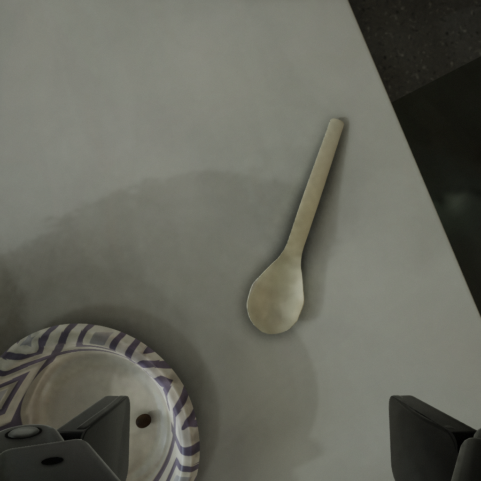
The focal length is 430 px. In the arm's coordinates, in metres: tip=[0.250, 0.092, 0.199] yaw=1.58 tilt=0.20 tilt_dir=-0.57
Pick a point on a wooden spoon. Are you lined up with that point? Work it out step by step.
Wooden spoon: pixel (281, 280)
Going straight down, the gripper lands at: (274, 318)
Error right in the image ≈ 0.004 m
Error up in the image ≈ 0.026 m
Image right, in the arm's axes = (cos(yaw), sin(yaw)) = (cos(1.58), sin(1.58)) = (-0.009, 1.000)
Image up, in the arm's axes = (-sin(yaw), cos(yaw)) = (-1.000, -0.009)
Move = error right * image right + error up * image up = 0.004 * (-0.009, 1.000) + 0.026 * (-1.000, -0.009) = (-0.026, 0.004) m
New position = tip + move = (0.250, 0.092) + (-0.026, 0.004) = (0.224, 0.096) m
Distance to move = sqrt((-0.026)^2 + 0.004^2) = 0.026 m
Lined up (within 0.02 m)? 0.026 >= 0.02, so no
